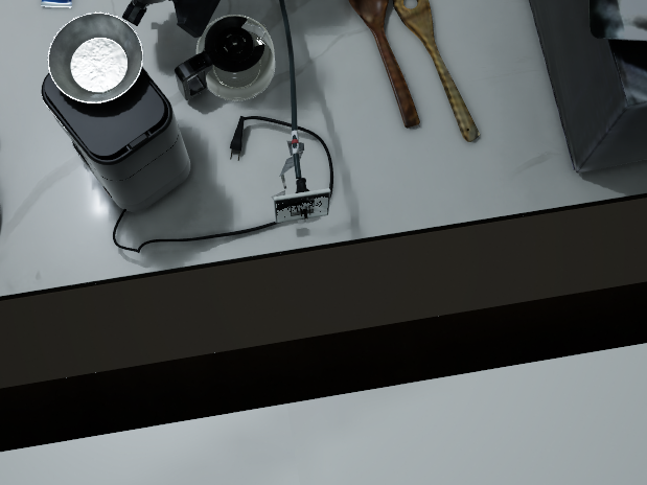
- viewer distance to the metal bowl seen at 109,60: 1.67 m.
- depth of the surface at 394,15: 1.97 m.
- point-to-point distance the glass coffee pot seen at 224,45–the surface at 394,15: 0.31 m.
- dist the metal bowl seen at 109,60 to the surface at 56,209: 0.32 m.
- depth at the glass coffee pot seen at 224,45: 1.85 m.
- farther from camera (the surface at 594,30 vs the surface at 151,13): The surface at 151,13.
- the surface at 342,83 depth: 1.94 m.
